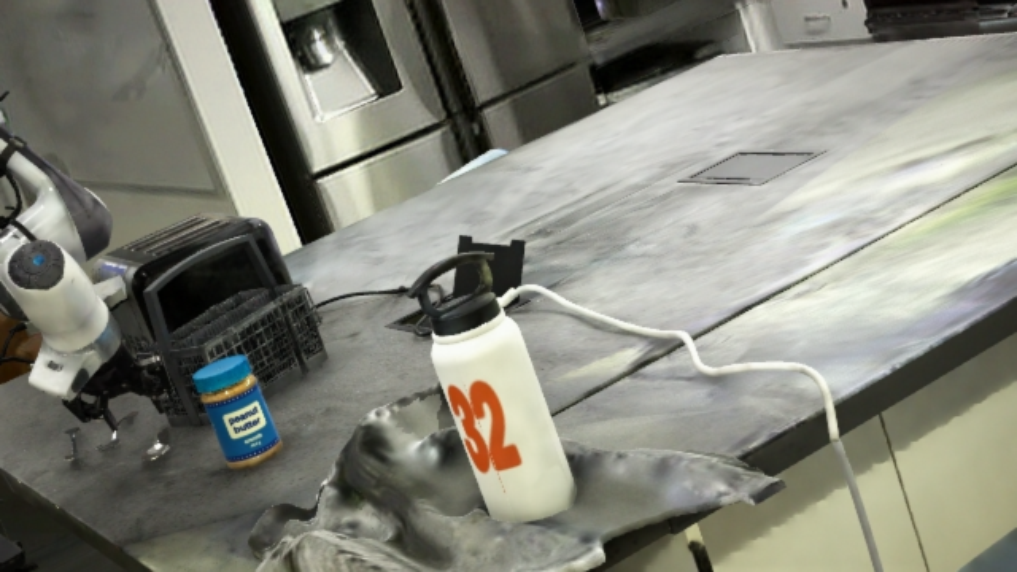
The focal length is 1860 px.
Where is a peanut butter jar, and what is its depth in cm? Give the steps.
Pixel: (248, 410)
Opposite edges: (228, 389), (259, 465)
Size in pixels = sqrt((259 - 228)**2 + (465 - 389)**2) = 82 px
True size ~ 10.5 cm
Distance from the camera = focal length * true size / size in pixels = 1860 * 10.5 / 82 = 238.2 cm
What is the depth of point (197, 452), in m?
2.489
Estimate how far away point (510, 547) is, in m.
1.769
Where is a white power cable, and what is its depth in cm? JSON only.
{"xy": [642, 331], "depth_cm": 230.2}
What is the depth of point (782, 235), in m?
2.517
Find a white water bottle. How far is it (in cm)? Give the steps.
Pixel: (496, 413)
Opposite edges: (461, 435), (546, 404)
Size in pixels = sqrt((546 - 461)**2 + (435 - 404)**2) = 90 px
True size ~ 8.9 cm
Distance from the camera = focal length * true size / size in pixels = 1860 * 8.9 / 90 = 183.9 cm
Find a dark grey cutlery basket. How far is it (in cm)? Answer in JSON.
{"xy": [272, 323], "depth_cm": 262.5}
